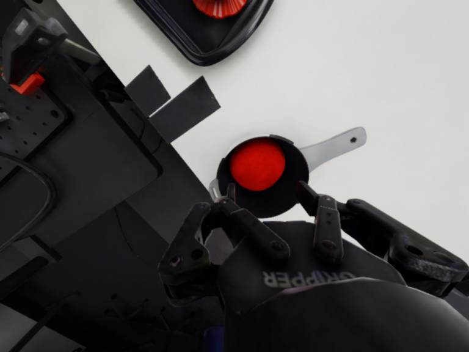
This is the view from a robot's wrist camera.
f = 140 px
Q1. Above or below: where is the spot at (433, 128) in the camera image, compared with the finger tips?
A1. The spot at (433, 128) appears above the finger tips in the camera image.

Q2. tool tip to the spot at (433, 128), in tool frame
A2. I can touch the spot at (433, 128) with my fingertips by moving 28.0 cm right, 6.1 cm up and 8.7 cm forward.

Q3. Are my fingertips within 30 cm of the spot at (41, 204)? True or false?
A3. False.

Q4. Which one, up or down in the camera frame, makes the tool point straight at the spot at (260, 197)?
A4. To be aimed dead at the spot at (260, 197), I should move in my camera view down.

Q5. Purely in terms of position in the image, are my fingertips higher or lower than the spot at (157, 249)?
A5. In the image, the fingertips appear higher than the spot at (157, 249).

